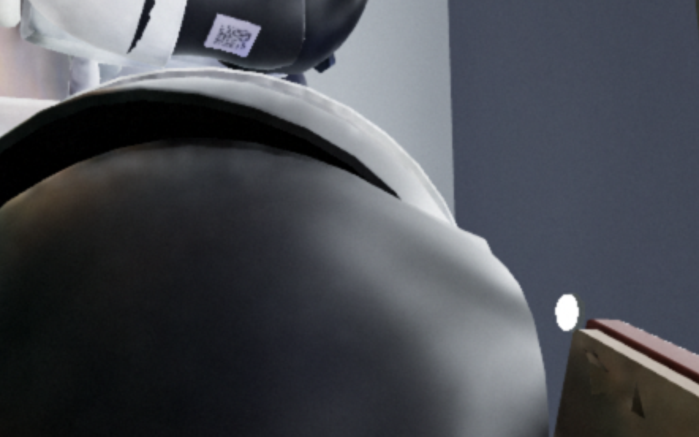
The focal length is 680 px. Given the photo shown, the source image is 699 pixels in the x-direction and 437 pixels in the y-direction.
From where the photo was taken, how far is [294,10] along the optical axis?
27.1 centimetres

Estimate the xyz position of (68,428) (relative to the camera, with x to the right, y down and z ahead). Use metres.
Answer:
(-0.021, 0.016, 0.046)

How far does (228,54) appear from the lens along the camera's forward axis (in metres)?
0.288

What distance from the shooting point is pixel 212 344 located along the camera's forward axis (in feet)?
0.164

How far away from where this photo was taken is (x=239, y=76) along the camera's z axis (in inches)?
4.71

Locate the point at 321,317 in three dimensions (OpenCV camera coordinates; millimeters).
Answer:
(-3, 8, 54)

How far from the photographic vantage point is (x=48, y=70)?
0.375 metres

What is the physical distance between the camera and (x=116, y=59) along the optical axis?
0.331 m

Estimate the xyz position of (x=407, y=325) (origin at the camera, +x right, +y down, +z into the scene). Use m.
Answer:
(0.004, 0.009, 0.056)

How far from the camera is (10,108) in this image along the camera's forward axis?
17.1 centimetres

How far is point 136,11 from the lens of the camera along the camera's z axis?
254 millimetres

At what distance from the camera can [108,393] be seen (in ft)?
0.156
